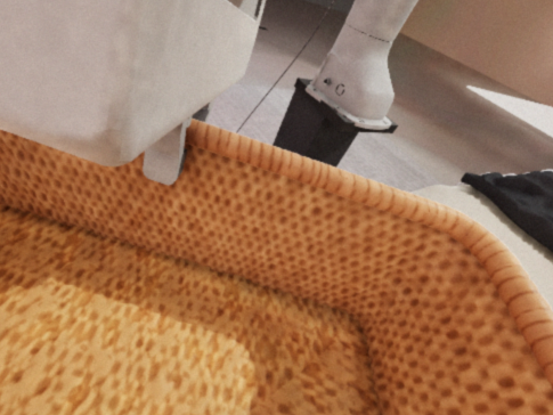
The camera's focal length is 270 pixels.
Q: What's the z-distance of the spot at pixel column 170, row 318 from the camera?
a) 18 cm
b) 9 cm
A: a
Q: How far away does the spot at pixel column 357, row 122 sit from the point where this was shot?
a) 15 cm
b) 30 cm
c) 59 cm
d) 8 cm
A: c
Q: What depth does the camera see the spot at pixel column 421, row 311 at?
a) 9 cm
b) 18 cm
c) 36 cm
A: b
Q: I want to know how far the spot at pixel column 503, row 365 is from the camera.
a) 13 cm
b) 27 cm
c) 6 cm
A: a
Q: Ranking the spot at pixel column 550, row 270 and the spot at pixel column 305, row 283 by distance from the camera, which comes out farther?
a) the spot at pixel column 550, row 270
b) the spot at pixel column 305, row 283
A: a
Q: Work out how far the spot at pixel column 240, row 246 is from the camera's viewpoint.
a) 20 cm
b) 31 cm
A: a
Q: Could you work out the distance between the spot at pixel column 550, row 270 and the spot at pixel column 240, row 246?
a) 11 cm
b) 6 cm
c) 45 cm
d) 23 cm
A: c
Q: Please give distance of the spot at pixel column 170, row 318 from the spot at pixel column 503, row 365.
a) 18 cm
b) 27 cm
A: a
